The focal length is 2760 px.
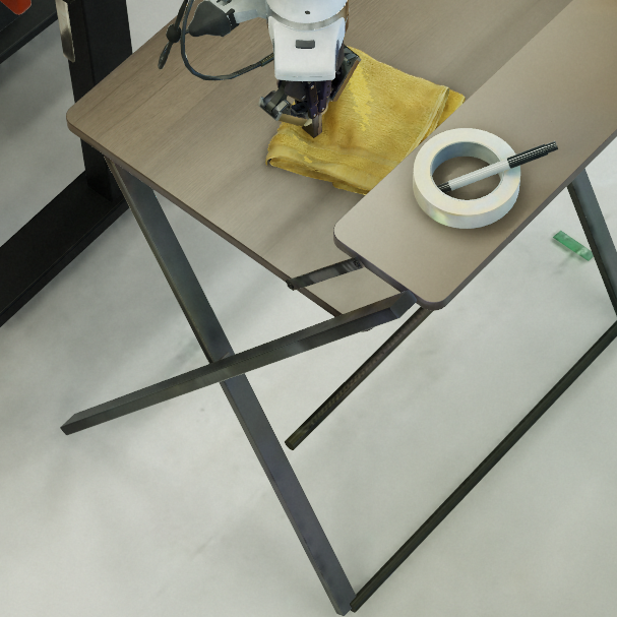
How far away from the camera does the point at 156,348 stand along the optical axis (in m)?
3.784

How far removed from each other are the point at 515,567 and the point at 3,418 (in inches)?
28.30

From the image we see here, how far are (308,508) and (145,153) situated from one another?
1.900ft

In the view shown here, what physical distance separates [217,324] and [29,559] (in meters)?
0.522

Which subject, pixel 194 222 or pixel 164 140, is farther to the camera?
pixel 194 222

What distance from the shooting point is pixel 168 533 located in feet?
11.882

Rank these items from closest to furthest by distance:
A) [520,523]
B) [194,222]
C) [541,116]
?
[541,116]
[520,523]
[194,222]

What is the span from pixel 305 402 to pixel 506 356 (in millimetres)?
284

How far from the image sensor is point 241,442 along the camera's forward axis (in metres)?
3.697

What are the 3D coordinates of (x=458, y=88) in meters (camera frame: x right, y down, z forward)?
(0.171, -0.249, 3.128)

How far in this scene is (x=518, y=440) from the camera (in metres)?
3.692

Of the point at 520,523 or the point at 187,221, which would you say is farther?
the point at 187,221

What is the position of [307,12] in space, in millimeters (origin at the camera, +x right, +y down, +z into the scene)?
(-1, -307, 2862)

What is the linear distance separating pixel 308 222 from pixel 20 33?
100.1cm

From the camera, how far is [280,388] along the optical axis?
3.744 m

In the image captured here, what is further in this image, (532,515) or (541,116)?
(532,515)

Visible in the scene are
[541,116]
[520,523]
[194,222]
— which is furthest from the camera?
[194,222]

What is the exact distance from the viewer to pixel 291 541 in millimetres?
3612

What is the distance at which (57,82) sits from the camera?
13.282 feet

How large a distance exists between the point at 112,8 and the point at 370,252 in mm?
830

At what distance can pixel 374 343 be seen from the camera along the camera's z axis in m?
3.783

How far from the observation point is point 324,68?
112.80 inches

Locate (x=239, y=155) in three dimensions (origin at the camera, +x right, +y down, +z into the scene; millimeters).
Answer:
(-77, -171, 3078)
